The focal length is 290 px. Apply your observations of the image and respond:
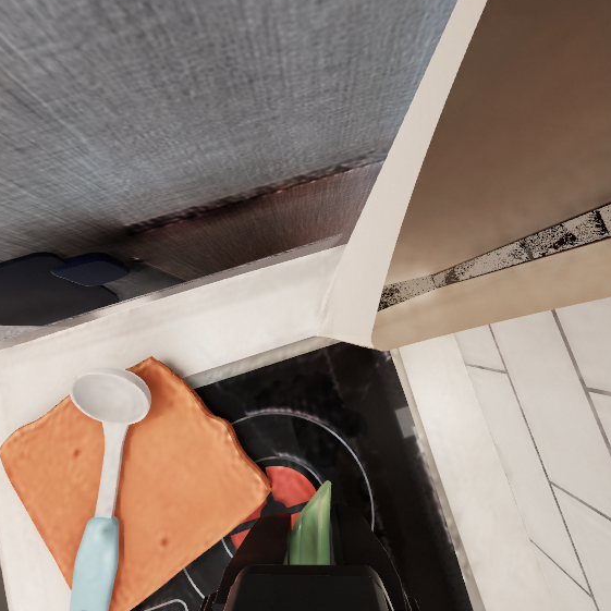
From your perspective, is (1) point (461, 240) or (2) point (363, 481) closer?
(1) point (461, 240)

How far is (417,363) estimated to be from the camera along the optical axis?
0.556 feet

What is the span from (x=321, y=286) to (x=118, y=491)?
154 mm

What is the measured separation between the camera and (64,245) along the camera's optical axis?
0.233 metres

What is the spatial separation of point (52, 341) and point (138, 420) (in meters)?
0.078

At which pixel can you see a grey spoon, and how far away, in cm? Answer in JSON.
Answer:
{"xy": [100, 557], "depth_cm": 14.6}

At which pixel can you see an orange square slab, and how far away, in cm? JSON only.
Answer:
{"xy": [203, 459], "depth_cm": 15.5}

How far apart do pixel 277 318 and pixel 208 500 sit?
101 millimetres

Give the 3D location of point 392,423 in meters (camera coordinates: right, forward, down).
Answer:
(0.049, 0.163, 0.065)

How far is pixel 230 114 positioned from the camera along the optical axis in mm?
154

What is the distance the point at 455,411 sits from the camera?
167 millimetres

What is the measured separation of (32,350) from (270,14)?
213 mm

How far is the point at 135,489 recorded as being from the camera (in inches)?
6.08

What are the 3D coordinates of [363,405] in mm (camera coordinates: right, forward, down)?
(33, 164, 56)

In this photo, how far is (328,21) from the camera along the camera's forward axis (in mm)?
120

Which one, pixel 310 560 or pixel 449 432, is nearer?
pixel 310 560

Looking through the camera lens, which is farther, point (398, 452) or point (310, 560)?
point (398, 452)

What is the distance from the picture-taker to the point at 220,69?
0.418ft

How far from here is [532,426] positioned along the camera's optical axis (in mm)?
129
